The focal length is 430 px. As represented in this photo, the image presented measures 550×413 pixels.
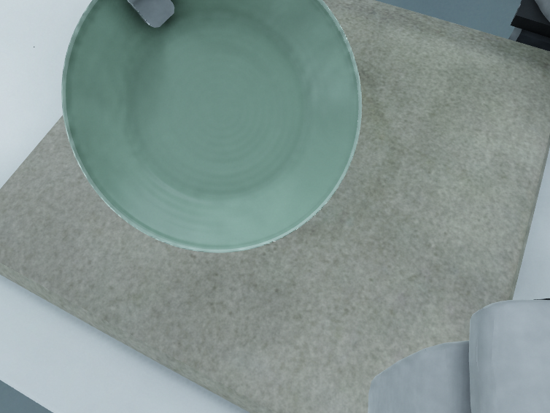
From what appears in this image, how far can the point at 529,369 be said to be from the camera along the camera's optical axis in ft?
0.35

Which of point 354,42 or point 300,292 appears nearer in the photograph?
point 300,292

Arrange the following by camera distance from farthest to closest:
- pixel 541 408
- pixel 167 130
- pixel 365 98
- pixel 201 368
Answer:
pixel 365 98, pixel 201 368, pixel 167 130, pixel 541 408

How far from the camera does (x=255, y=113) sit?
28.1 centimetres

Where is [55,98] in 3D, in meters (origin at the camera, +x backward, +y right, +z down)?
(-0.528, -0.272, -0.134)

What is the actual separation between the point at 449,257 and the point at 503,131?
14.8cm

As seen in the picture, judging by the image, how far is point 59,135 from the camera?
44.0cm

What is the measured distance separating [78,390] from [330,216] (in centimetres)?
27.3

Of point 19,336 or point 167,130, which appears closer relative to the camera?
point 167,130

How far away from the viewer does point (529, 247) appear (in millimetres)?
419

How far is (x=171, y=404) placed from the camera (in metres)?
0.37

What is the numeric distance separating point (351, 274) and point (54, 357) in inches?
11.11

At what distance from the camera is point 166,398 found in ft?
1.23

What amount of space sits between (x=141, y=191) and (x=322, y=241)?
0.17 meters

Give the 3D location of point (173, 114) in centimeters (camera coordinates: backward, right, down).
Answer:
(-26.8, -6.3, -5.8)

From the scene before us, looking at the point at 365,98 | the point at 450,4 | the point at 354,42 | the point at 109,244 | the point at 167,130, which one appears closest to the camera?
the point at 167,130

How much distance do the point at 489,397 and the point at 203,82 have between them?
22.8 centimetres

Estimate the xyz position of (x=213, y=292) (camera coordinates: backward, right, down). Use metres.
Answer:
(-0.359, -0.052, 0.073)

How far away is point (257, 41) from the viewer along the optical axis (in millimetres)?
274

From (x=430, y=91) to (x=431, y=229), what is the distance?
0.16m

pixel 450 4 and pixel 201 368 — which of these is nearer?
pixel 201 368

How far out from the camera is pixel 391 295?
0.35 metres

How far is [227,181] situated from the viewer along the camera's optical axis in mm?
282
